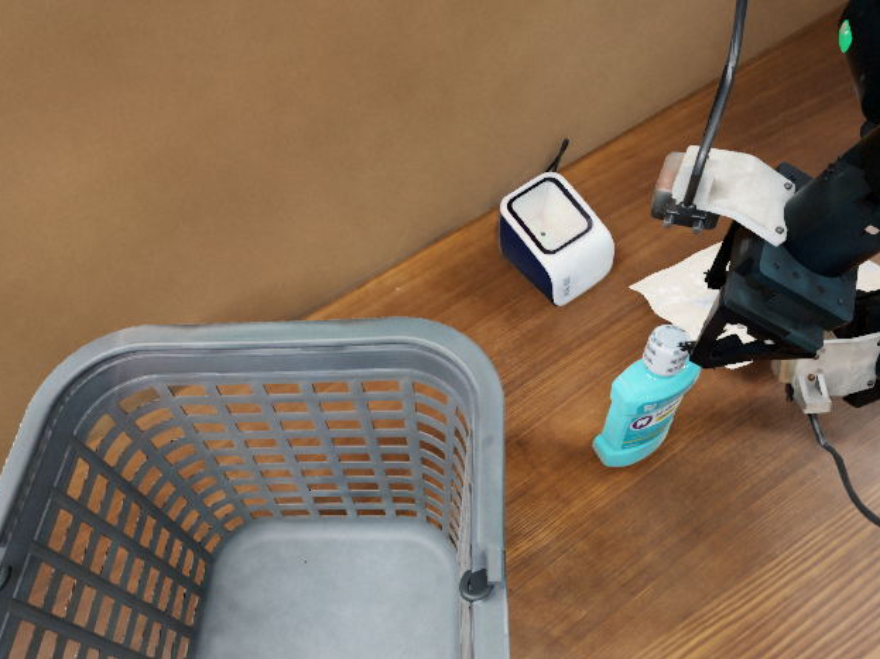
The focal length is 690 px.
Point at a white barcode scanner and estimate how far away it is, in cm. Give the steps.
Pixel: (569, 234)
Opposite edges: (513, 192), (591, 286)
Size in the image = √((591 - 513)² + (286 - 192)²) = 122 px
Physical size ≈ 13.8 cm
Depth = focal length · physical size / size in the image = 690 · 13.8 / 122 = 78.0 cm
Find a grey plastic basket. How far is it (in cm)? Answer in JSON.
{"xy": [278, 608], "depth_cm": 61.3}
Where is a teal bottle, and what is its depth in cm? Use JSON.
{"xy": [660, 395], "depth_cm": 56.2}
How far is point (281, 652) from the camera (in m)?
0.592
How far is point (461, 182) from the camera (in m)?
0.818
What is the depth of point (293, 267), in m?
0.764
